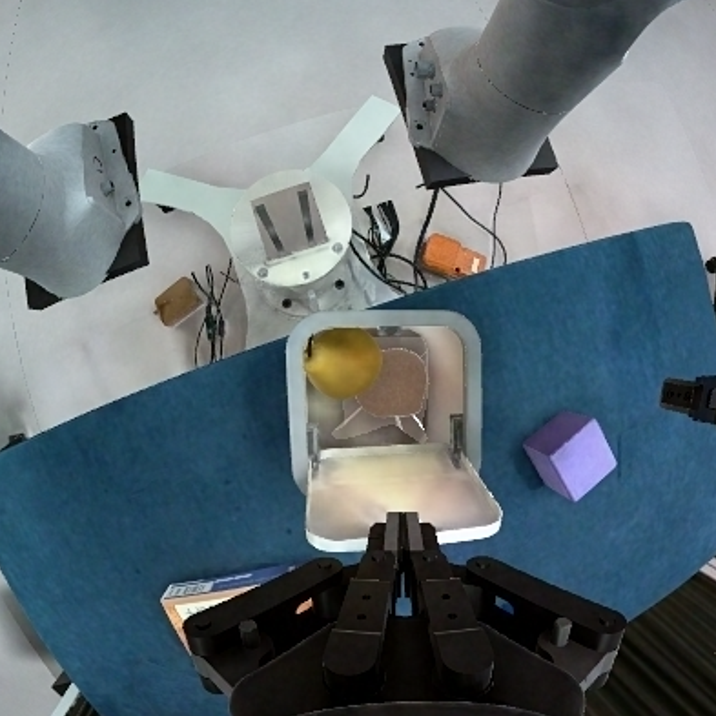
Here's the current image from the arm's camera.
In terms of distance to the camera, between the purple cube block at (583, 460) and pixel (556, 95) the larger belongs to the purple cube block at (583, 460).
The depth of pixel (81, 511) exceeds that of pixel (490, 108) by 11cm.
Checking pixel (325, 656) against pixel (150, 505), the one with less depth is pixel (325, 656).
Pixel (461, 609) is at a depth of 9cm.
